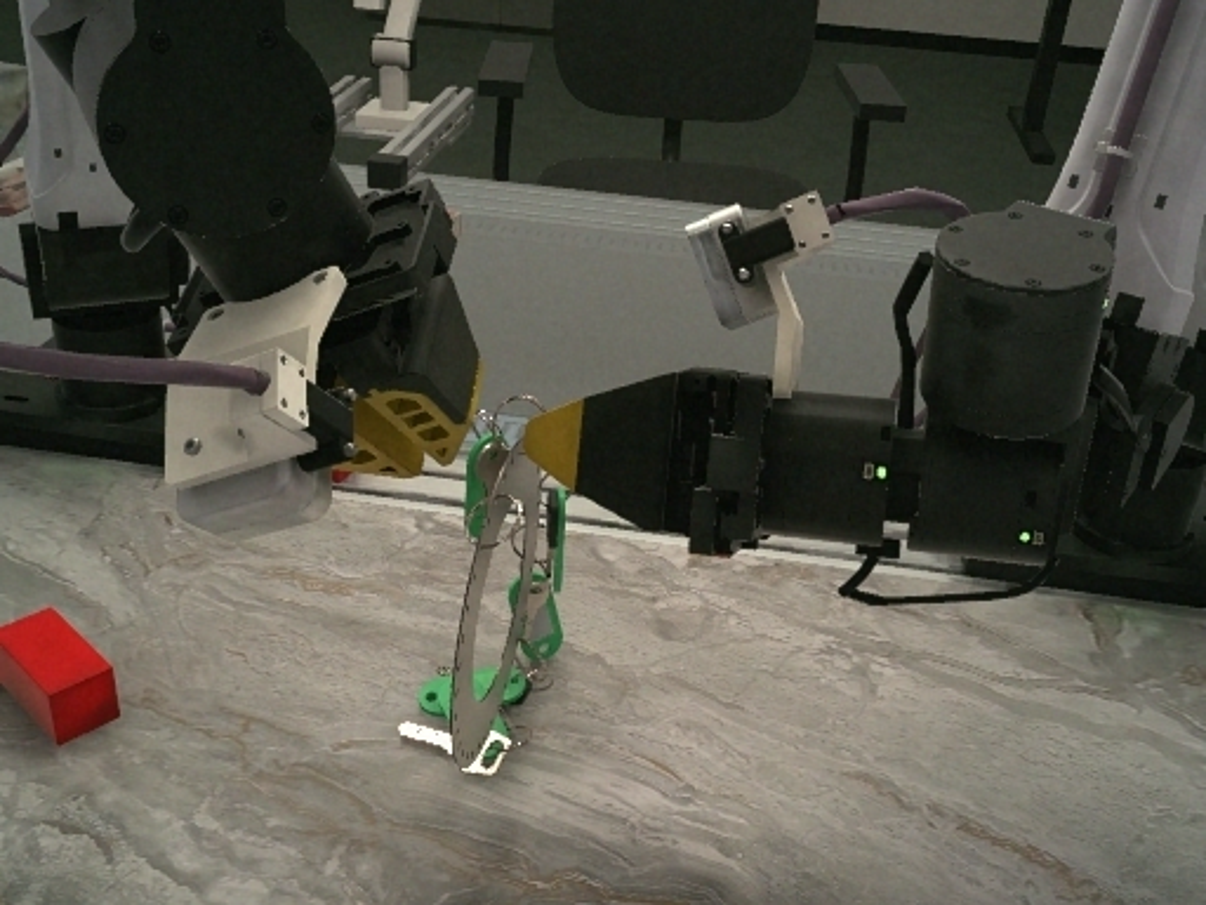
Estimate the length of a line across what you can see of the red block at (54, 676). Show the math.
Actual size ≈ 4.2 cm
Endpoints: (22, 706), (89, 645)
Apparent size = √((89 − 22)² + (706 − 645)²) = 91 px
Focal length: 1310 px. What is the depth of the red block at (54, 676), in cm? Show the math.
Depth = focal length × actual size ÷ apparent size = 1310 × 4.2 ÷ 91 = 60.5 cm
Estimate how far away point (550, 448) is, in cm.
50.6
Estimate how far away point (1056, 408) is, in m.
0.438
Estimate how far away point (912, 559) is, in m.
0.752
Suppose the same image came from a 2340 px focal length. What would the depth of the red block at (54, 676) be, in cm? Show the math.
Depth = focal length × actual size ÷ apparent size = 2340 × 4.2 ÷ 91 = 108.0 cm
